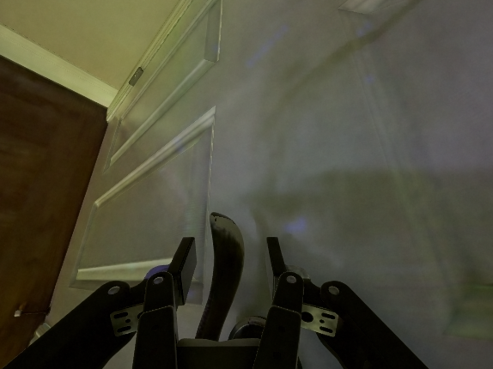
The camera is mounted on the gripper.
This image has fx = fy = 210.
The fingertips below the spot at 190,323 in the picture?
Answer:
No.
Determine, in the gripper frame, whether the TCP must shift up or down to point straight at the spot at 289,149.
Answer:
up
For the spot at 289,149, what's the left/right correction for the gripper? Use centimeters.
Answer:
4.9 right
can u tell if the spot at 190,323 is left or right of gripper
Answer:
left
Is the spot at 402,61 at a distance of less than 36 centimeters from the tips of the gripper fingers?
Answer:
Yes.
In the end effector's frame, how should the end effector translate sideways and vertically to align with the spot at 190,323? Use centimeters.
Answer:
4.3 left; 10.4 down
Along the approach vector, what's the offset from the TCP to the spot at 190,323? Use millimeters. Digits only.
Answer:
27
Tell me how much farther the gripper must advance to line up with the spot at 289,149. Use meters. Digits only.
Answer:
0.056
